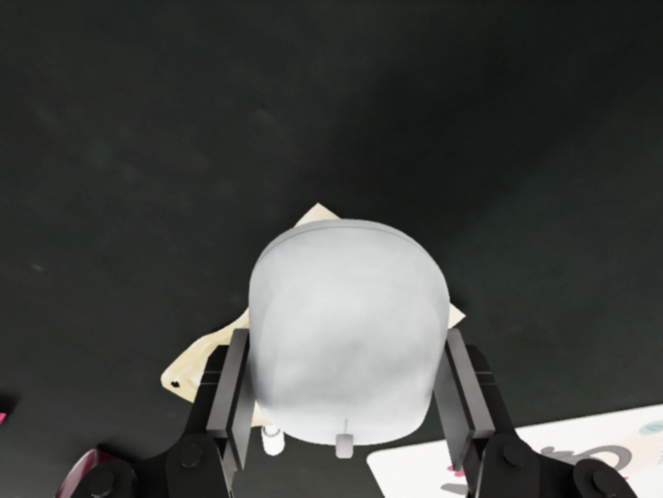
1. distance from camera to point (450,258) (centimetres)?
21.2 centimetres
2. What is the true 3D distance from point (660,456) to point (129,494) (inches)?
16.9 inches
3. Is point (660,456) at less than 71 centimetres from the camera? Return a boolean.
True
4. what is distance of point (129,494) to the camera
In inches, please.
3.4 inches
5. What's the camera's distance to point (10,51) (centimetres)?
15.2 centimetres
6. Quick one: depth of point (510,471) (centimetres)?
8.9 centimetres
